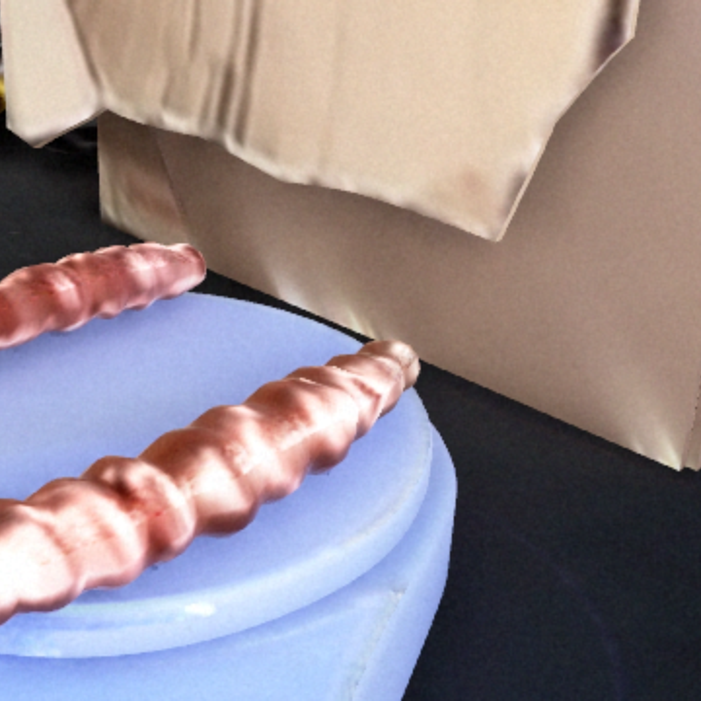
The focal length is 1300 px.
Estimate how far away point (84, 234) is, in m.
0.48
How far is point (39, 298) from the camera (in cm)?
30.2
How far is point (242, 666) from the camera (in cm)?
22.8
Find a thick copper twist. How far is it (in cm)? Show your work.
Pixel: (145, 497)
Endpoints: (152, 442), (194, 539)
Size in pixels = sqrt((194 - 152)^2 + (539 - 442)^2) = 106 px
Actual size: about 1.9 cm
Depth = focal length * actual size / size in pixels = 1300 * 1.9 / 106 = 23.3 cm
